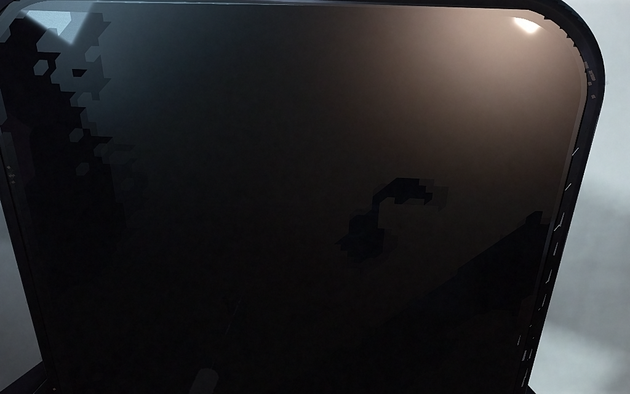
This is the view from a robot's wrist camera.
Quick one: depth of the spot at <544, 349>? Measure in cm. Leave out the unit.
22.8
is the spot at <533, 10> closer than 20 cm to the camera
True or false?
True.
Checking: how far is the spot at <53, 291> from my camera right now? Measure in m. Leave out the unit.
0.090
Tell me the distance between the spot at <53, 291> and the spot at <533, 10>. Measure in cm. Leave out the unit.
7.9
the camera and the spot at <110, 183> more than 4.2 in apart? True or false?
False.
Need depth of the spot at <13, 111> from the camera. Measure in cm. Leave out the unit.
7.6
